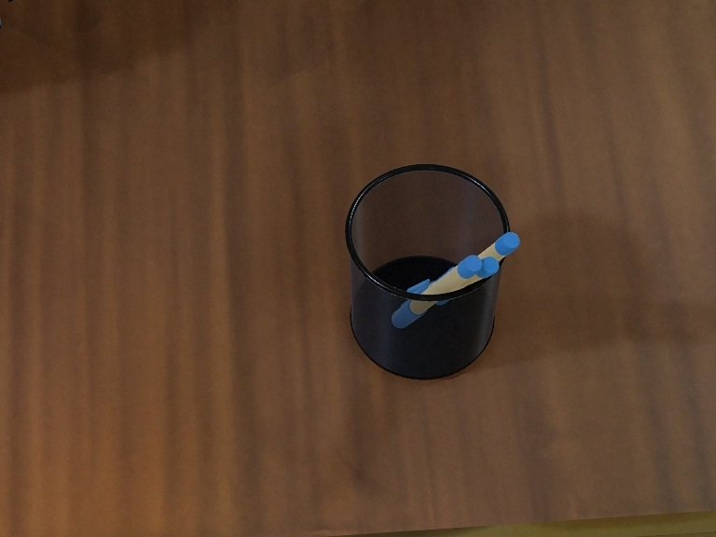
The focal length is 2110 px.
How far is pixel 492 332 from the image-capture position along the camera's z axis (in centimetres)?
120.5

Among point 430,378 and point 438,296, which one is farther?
point 430,378

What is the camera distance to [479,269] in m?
1.077

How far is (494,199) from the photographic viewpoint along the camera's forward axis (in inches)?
45.21

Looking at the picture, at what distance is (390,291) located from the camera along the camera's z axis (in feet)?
3.662

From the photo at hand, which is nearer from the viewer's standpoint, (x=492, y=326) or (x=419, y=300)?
(x=419, y=300)

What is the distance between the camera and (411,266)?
1.231 meters

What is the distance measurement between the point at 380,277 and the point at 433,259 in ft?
0.108

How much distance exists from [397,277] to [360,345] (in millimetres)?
51

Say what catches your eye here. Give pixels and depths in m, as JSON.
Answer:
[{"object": "blue capped beige pen", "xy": [500, 253], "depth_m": 1.094}]

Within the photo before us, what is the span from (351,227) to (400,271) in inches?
3.81

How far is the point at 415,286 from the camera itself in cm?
119.5

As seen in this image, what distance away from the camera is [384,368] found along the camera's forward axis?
1.191 meters

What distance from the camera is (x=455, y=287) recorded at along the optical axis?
111.0 centimetres

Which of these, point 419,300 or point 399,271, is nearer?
point 419,300

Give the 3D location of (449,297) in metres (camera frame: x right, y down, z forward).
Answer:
(0.049, 0.016, 1.115)

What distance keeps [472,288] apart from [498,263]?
3.9cm

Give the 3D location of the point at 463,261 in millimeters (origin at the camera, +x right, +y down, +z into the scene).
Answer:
(54, -4, 1078)
